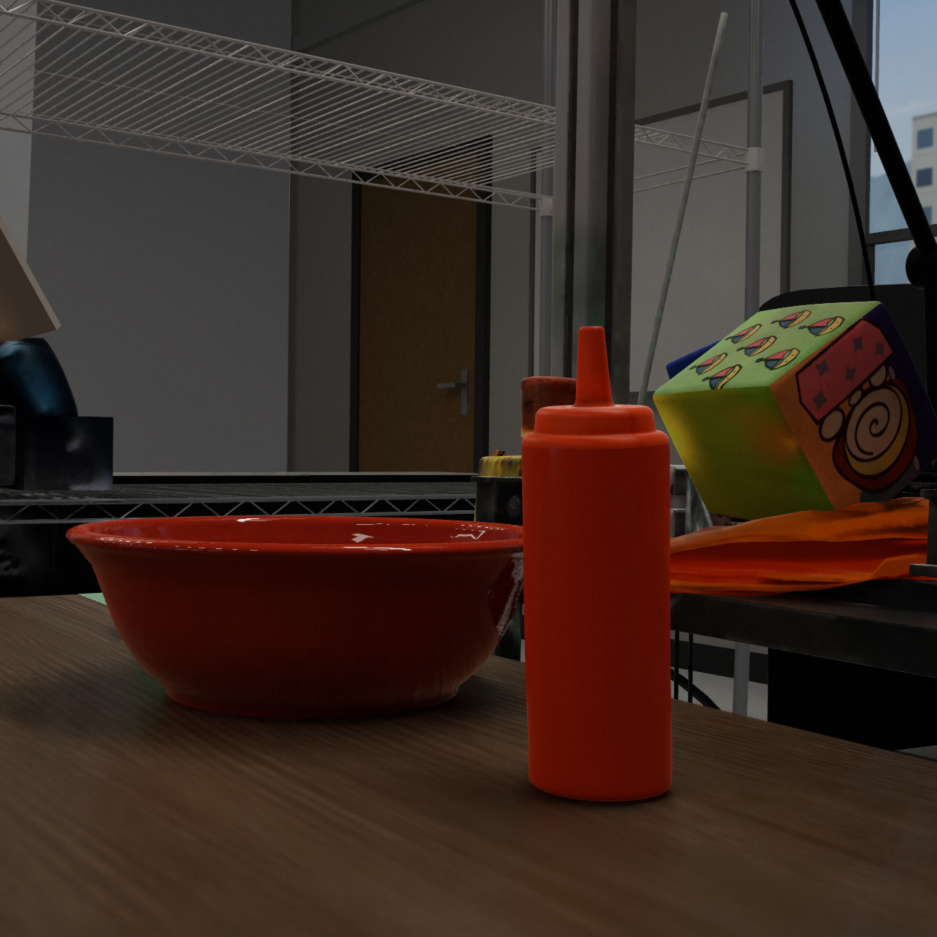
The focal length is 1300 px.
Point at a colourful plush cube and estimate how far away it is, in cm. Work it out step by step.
Location: (790, 387)
Endpoints: (687, 471), (914, 364)
Span in the image = √((914 − 687)² + (471 − 364)²) = 251 px
Actual span ≈ 10.7 cm
Distance = focal length × actual span ÷ span in the image = 1300 × 10.7 ÷ 251 = 55.4 cm
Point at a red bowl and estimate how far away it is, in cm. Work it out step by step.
Location: (251, 583)
Endpoints: (111, 616), (512, 616)
Span in the image = 512 − 111 = 401 px
Actual span ≈ 12.3 cm
Distance = focal length × actual span ÷ span in the image = 1300 × 12.3 ÷ 401 = 39.9 cm
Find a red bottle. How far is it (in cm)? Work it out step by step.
Location: (608, 652)
Endpoints: (593, 326), (601, 801)
Span in the image = √((601 − 593)² + (801 − 326)²) = 475 px
Actual span ≈ 11.0 cm
Distance = focal length × actual span ÷ span in the image = 1300 × 11.0 ÷ 475 = 30.1 cm
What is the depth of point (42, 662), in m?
0.484
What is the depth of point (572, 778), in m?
0.301
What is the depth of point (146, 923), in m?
0.220
